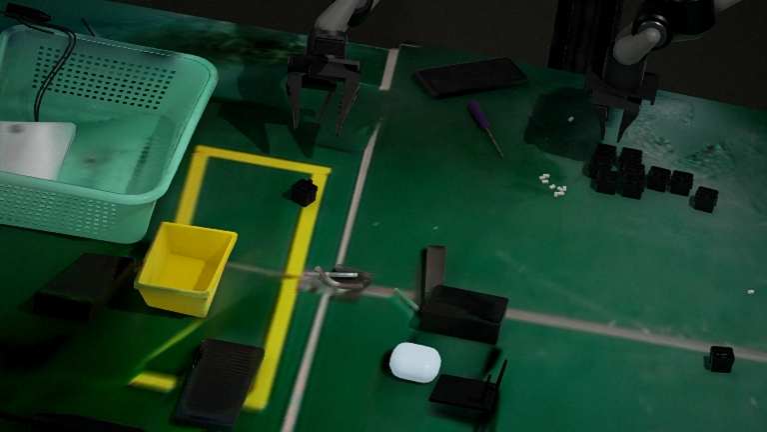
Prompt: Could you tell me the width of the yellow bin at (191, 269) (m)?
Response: 0.11

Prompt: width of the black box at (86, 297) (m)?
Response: 0.07

